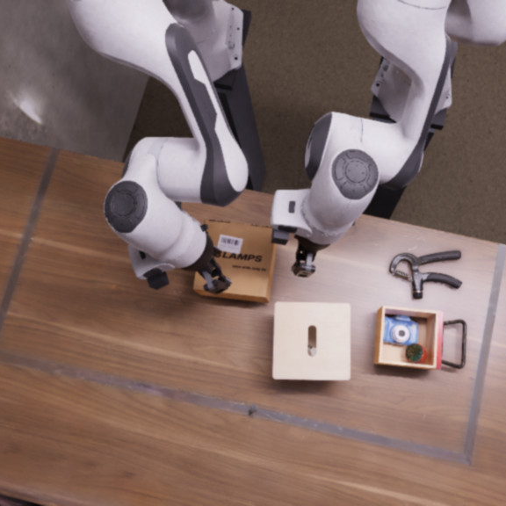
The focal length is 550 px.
What would you say the width of the light wooden box near 291,347 is? About 15.0 centimeters.
